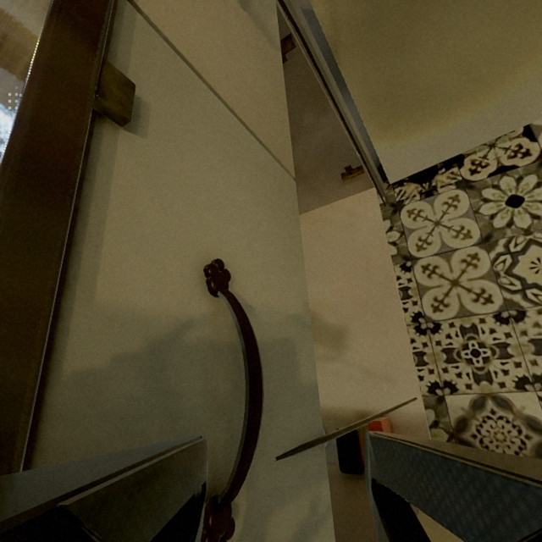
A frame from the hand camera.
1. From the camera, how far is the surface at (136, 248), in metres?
0.133
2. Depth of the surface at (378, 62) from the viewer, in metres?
0.623
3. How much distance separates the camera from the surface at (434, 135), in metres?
0.827
